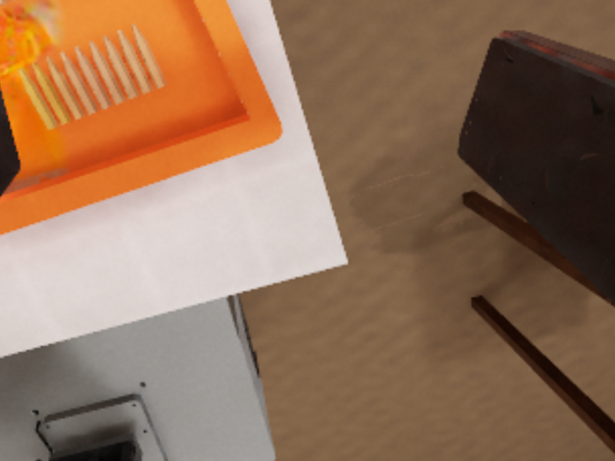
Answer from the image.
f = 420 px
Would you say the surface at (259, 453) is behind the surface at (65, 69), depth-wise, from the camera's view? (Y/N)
Y
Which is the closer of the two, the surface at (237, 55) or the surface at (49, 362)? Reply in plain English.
Measured from the camera, the closer of the surface at (237, 55) and the surface at (49, 362) is the surface at (237, 55).
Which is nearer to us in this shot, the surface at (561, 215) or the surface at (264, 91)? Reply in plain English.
Comparing the surface at (561, 215) with the surface at (264, 91), the nearer to the camera is the surface at (561, 215).
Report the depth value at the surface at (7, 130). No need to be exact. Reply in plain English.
The depth at the surface at (7, 130) is 7 centimetres.
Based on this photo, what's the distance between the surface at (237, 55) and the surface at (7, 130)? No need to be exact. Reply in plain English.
The estimated distance from the surface at (7, 130) to the surface at (237, 55) is 7 centimetres.
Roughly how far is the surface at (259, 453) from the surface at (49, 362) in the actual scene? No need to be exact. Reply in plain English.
In the real scene, the surface at (259, 453) and the surface at (49, 362) are separated by 41 centimetres, point to point.
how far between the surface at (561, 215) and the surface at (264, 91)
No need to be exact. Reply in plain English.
The Euclidean distance from the surface at (561, 215) to the surface at (264, 91) measures 8 centimetres.
